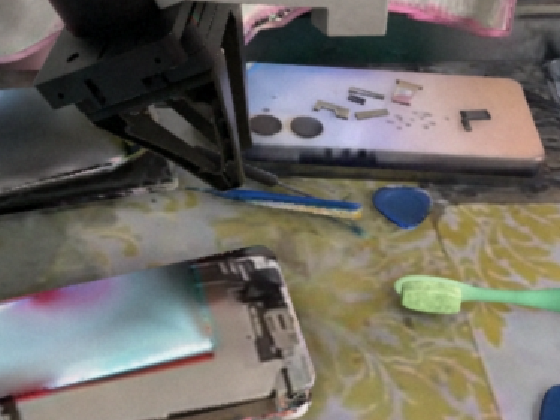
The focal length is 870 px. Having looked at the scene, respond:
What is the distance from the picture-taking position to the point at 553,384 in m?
0.372

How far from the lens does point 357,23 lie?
34.4 cm

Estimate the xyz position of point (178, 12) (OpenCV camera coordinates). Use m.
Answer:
(-0.038, -0.074, 0.329)

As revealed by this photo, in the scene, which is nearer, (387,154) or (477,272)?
(477,272)

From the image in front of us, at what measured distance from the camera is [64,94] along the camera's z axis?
341 millimetres

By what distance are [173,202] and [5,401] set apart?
0.141 metres

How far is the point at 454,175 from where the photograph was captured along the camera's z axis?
46.6 cm

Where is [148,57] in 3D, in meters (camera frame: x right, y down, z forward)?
(-0.049, -0.057, 0.324)

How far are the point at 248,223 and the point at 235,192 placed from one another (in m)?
0.018

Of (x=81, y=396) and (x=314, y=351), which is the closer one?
(x=81, y=396)

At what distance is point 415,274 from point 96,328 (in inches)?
5.96

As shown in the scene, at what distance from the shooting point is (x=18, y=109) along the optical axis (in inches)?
18.53

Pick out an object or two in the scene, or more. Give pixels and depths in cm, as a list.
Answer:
- green toothbrush [409, 292]: 38.5 cm
- pastel phone [411, 130]: 46.9 cm
- phone component [159, 341]: 35.3 cm

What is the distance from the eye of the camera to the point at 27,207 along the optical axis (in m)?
0.420

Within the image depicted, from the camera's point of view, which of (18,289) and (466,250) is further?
(466,250)

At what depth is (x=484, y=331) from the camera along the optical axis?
0.390 m

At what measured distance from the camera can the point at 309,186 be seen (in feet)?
1.482

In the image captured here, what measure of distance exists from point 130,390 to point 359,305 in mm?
114
